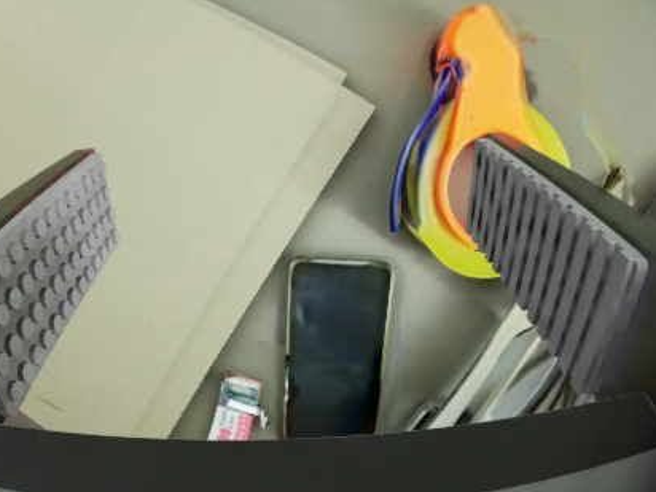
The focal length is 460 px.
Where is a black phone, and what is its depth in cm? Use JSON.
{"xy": [360, 296], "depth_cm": 33.3}
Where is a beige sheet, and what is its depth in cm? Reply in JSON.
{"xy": [212, 317], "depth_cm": 34.3}
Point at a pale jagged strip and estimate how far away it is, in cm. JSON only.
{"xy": [448, 411], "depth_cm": 31.5}
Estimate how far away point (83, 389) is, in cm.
36.1
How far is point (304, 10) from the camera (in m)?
0.303
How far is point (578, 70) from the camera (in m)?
0.303
